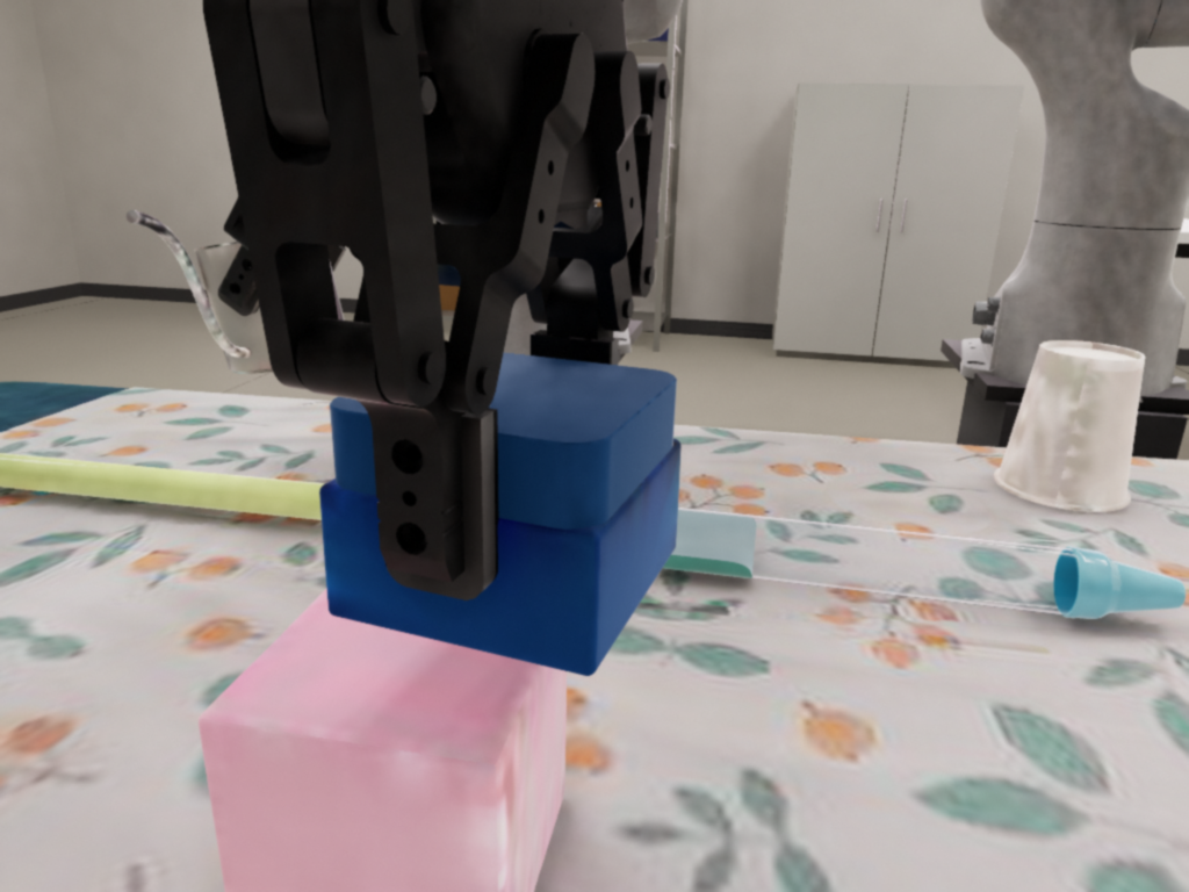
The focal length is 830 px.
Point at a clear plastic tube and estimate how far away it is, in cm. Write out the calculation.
Location: (786, 552)
Endpoints: (922, 598), (930, 533)
Size in the image = √((930 - 922)² + (598 - 533)²) = 65 px
True size ≈ 2.9 cm
Depth = focal length × true size / size in the image = 830 × 2.9 / 65 = 37.0 cm
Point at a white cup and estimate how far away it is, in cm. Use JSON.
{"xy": [1083, 390], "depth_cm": 47.2}
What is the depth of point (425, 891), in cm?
18.7
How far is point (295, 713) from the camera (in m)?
0.18
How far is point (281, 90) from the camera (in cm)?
10.8
